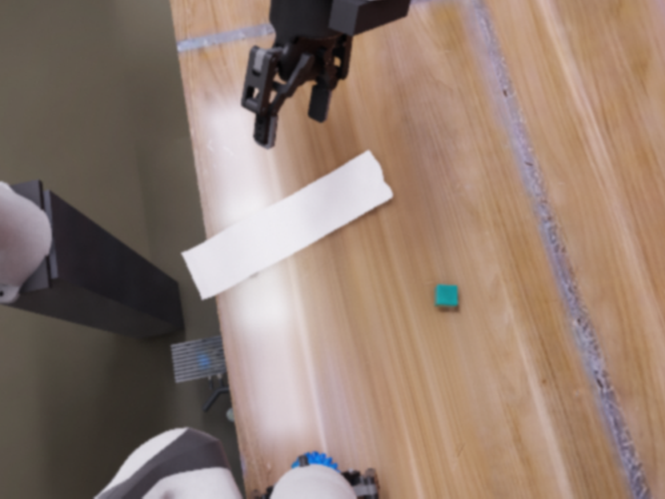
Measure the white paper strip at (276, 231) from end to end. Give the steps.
Physical size ≈ 30.8 cm
Edge pixels: (193, 277), (382, 173)
Apparent size = √((382 - 193)² + (277 - 173)²) = 216 px
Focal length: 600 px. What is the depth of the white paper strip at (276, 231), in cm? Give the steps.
Depth = focal length × physical size / apparent size = 600 × 30.8 / 216 = 85.6 cm
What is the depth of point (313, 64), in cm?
59.6
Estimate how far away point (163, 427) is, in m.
1.67
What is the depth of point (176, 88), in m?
1.92
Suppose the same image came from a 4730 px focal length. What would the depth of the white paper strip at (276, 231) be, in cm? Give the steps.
Depth = focal length × physical size / apparent size = 4730 × 30.8 / 216 = 674.5 cm
